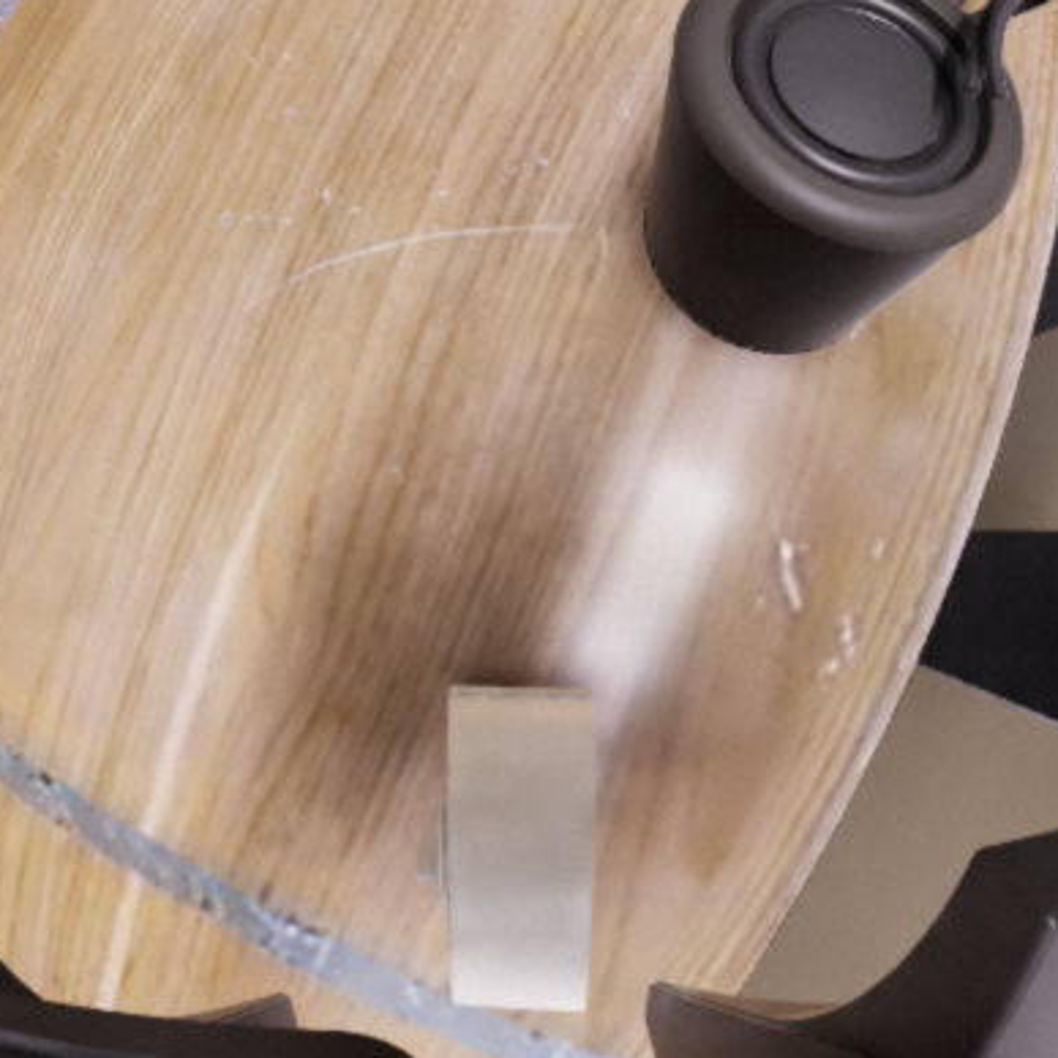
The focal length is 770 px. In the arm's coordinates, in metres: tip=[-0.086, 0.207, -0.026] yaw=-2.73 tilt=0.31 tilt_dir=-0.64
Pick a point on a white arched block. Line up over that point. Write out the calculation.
White arched block: at (516, 944)
Going straight down, the gripper lands at: (480, 971)
Gap right in the image ≈ 0.008 m
Gap up in the image ≈ 0.009 m
Image right, in the arm's axes = (cos(yaw), sin(yaw)) = (cos(-2.73), sin(-2.73)) = (-0.916, -0.400)
Image up, in the arm's axes = (-sin(yaw), cos(yaw)) = (0.400, -0.916)
Move = gap right × image right + gap up × image up = 0.008 × (-0.916, -0.400) + 0.009 × (0.400, -0.916) = (-0.004, -0.011) m
Goal = tip + move = (-0.086, 0.207) + (-0.004, -0.011) = (-0.090, 0.196) m
Length of the move = √((-0.004)² + (-0.011)²) = 0.012 m
Lined up before moving (within 0.02 m)? 0.012 < 0.02, so yes
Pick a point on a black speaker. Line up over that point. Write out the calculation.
Black speaker: at (775, 140)
Going straight down, the gripper lands at: (480, 971)
Gap right in the image ≈ 0.063 m
Gap up in the image ≈ 0.175 m
Image right, in the arm's axes = (cos(yaw), sin(yaw)) = (cos(-2.73), sin(-2.73)) = (-0.916, -0.400)
Image up, in the arm's axes = (-sin(yaw), cos(yaw)) = (0.400, -0.916)
Move = gap right × image right + gap up × image up = 0.063 × (-0.916, -0.400) + 0.175 × (0.400, -0.916) = (0.012, -0.185) m
Goal = tip + move = (-0.086, 0.207) + (0.012, -0.185) = (-0.074, 0.022) m
Length of the move = √(0.012² + (-0.185)²) = 0.185 m
Lined up before moving (within 0.02 m)? 0.185 ≥ 0.02, so no
